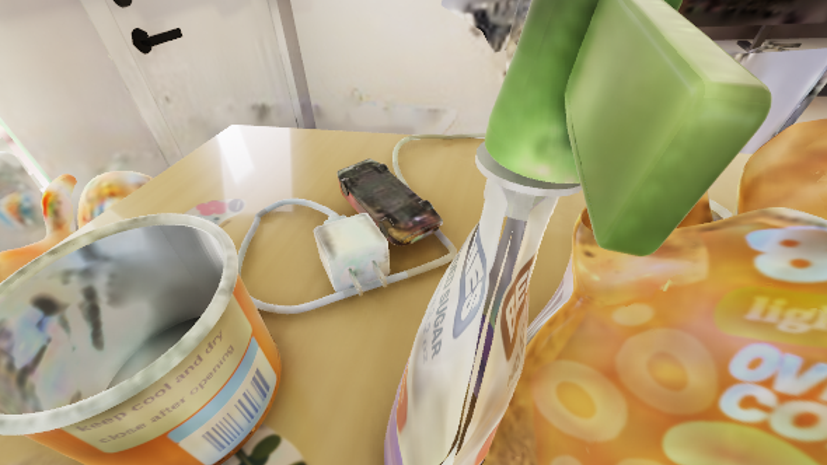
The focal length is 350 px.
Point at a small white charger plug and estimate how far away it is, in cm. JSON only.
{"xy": [356, 254], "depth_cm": 16.6}
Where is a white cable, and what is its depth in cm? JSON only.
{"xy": [254, 224], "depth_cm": 22.8}
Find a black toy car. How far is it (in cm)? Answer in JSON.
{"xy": [393, 199], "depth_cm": 20.2}
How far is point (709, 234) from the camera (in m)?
0.084
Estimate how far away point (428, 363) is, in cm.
6.3
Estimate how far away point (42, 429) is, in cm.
7.9
